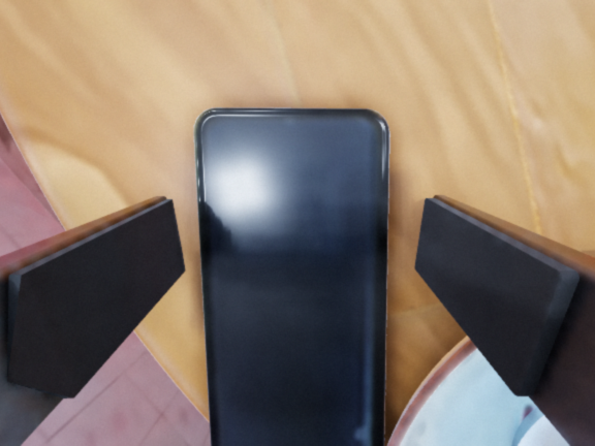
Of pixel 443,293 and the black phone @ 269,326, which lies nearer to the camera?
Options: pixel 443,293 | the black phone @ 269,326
pixel 443,293
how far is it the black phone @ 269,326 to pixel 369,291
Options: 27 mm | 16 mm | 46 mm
46 mm
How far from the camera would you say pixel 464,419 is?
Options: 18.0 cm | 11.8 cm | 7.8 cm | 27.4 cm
11.8 cm
